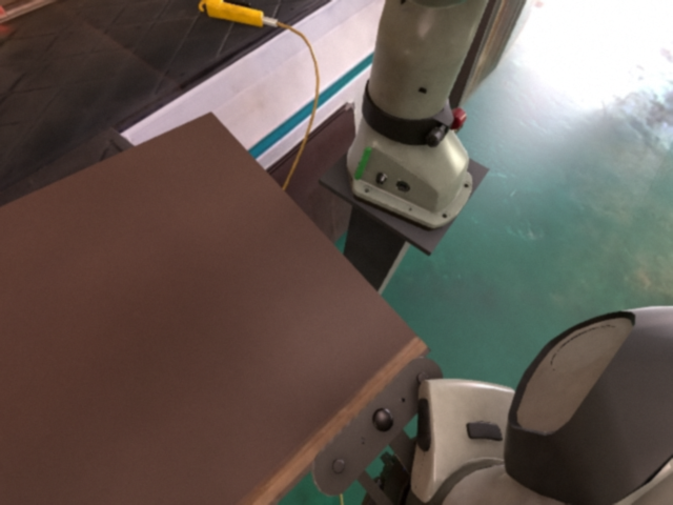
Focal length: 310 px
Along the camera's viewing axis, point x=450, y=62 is thirty-five centimetres out.
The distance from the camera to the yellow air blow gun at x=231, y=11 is seventy-five centimetres.
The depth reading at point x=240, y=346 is forty-one centimetres.
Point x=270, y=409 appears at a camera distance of thirty-eight centimetres.
